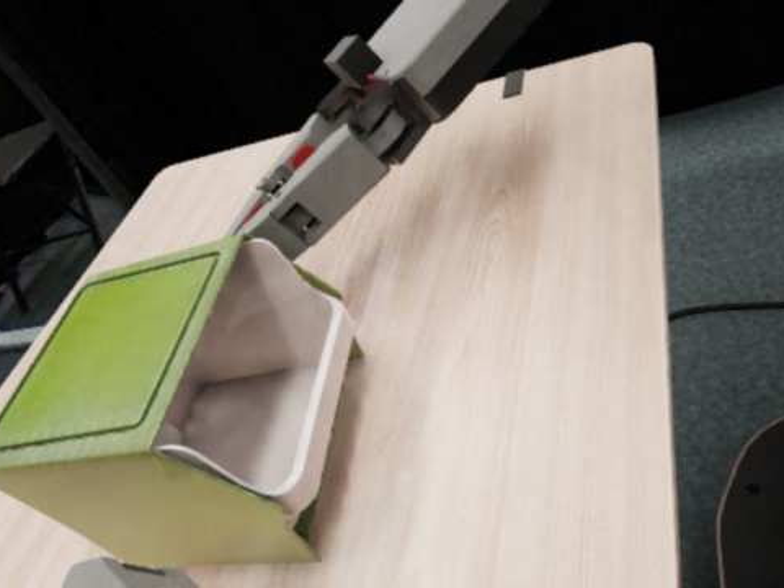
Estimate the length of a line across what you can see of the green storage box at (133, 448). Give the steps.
Real span: about 18.2 cm
Edges: (88, 276), (164, 566)
Span in pixels = sqrt((164 - 88)^2 + (566 - 276)^2) = 300 px
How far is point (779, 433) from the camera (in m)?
0.667
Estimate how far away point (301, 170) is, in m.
0.412
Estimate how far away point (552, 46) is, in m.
1.498
